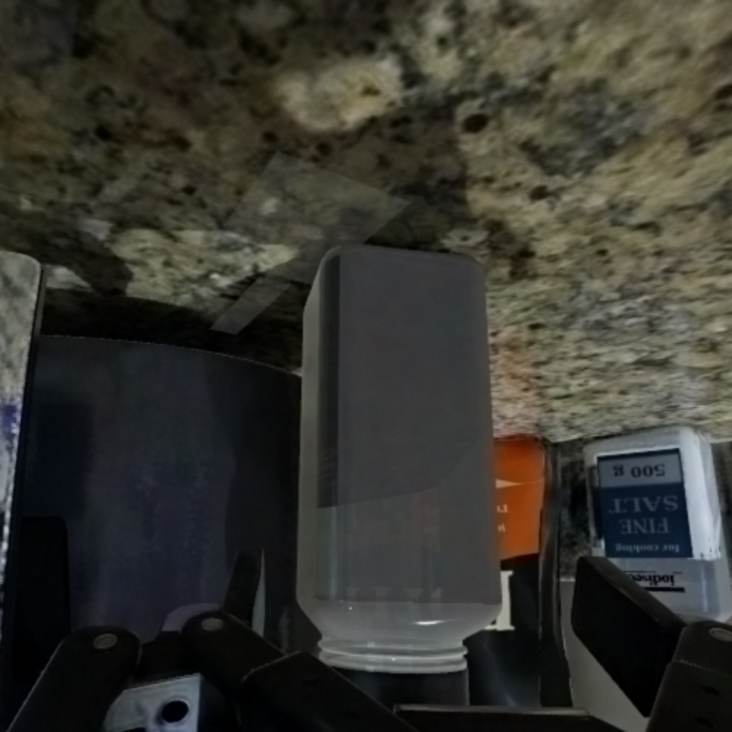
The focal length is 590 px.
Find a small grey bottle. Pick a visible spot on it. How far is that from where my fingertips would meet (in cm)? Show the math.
Where the fingertips would meet: at (412, 567), depth ≈ 16.9 cm
Small grey bottle: at (374, 485), depth ≈ 17.6 cm
Forward = object depth - fingertip depth = 17.6 - 16.9 = 0.7 cm
Right of the fingertips ≈ -1.0 cm
Down from the fingertips ≈ -2.2 cm
Total distance = sqrt(forward^2 + right^2 + down^2) = sqrt(0.7^2 + (-1.0)^2 + (-2.2)^2) = 2.5 cm
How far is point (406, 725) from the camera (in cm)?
7.9
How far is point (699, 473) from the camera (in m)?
0.397
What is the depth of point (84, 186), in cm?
17.3
